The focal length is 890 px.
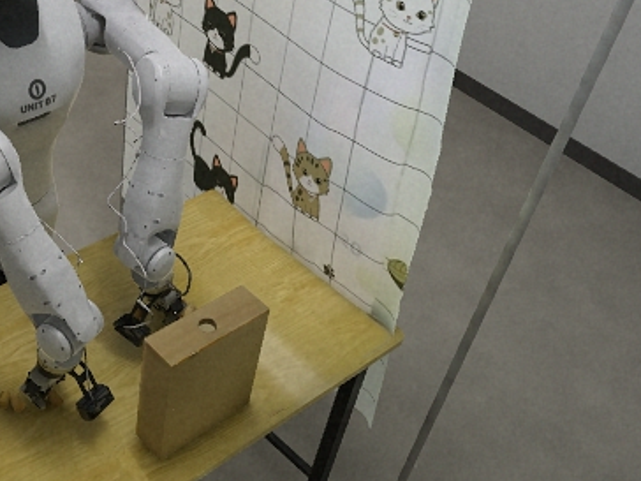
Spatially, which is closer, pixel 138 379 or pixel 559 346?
pixel 138 379

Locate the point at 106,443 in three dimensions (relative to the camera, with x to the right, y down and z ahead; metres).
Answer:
(-0.391, 0.373, 1.591)

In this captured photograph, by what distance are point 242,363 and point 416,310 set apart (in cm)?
157.1

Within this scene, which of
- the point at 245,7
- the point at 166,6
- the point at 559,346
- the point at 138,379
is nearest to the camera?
the point at 138,379

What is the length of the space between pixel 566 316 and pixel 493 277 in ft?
5.004

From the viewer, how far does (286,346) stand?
1862 mm

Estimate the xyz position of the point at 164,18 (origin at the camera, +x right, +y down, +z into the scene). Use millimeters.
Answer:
(-371, -529, 2114)

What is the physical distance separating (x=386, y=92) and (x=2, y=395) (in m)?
0.909

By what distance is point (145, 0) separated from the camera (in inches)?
84.46

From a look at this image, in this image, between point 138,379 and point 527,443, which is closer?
point 138,379

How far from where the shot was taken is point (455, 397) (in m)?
2.848

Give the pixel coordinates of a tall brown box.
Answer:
(176, 363)

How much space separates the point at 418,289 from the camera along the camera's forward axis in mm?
3187

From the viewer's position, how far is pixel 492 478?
2.643 meters

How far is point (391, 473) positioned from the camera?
8.470 feet

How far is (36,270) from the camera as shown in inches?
53.31

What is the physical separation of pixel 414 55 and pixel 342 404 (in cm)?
85.3

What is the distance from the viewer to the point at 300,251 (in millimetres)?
2046
